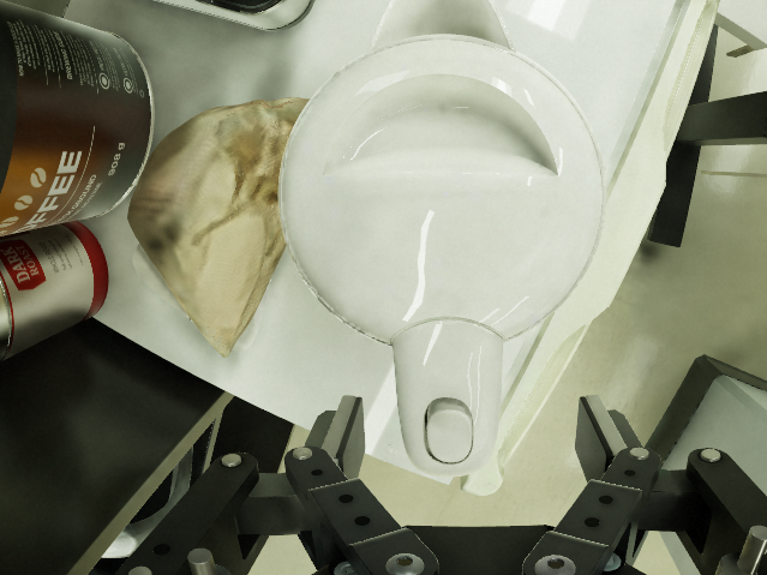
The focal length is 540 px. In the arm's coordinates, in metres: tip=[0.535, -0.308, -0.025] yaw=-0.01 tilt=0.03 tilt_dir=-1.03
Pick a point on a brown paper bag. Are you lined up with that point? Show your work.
Brown paper bag: at (190, 181)
Spot straight below the gripper: (469, 409)
Offset right in the image ≈ -0.167 m
Offset up in the image ≈ 0.078 m
Image right, in the arm's axes = (cos(yaw), sin(yaw)) = (cos(-0.01), sin(-0.01)) = (1.000, -0.010)
Image up, in the arm's axes = (-sin(yaw), cos(yaw)) = (0.010, 1.000)
Move = offset right × image right + offset up × image up = -0.167 × (1.000, -0.010) + 0.078 × (0.010, 1.000) = (-0.166, 0.080) m
Target = tip + move = (0.535, -0.308) + (-0.166, 0.080) = (0.369, -0.228) m
Length of the move = √((-0.166)² + 0.080²) = 0.184 m
Lined up (within 0.02 m)? 0.184 ≥ 0.02, so no
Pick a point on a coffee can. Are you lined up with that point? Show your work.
Coffee can: at (103, 142)
Spot straight below the gripper: (469, 409)
Offset right in the image ≈ -0.240 m
Offset up in the image ≈ 0.108 m
Image right, in the arm's axes = (cos(yaw), sin(yaw)) = (cos(-0.01), sin(-0.01)) = (1.000, -0.010)
Image up, in the arm's axes = (-sin(yaw), cos(yaw)) = (0.010, 1.000)
Move = offset right × image right + offset up × image up = -0.240 × (1.000, -0.010) + 0.108 × (0.010, 1.000) = (-0.239, 0.110) m
Target = tip + move = (0.535, -0.308) + (-0.239, 0.110) = (0.296, -0.198) m
Length of the move = √((-0.239)² + 0.110²) = 0.263 m
Lined up (within 0.02 m)? 0.263 ≥ 0.02, so no
